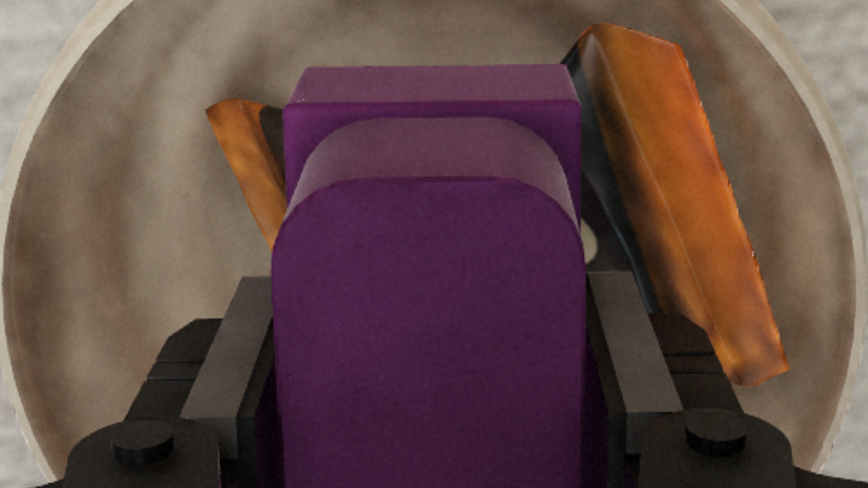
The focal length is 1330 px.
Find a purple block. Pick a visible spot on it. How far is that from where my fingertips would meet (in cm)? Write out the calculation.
Where the fingertips would meet: at (438, 376), depth ≈ 14.8 cm
Purple block: at (479, 291), depth ≈ 11.8 cm
Ahead = object depth - fingertip depth = 11.8 - 14.8 = -3.0 cm
Right of the fingertips ≈ 0.4 cm
Down from the fingertips ≈ -1.4 cm
Total distance = sqrt(ahead^2 + right^2 + down^2) = sqrt((-3.0)^2 + 0.4^2 + (-1.4)^2) = 3.3 cm
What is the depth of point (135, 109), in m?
0.193
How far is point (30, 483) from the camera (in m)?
0.241
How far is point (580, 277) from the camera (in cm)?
11.8
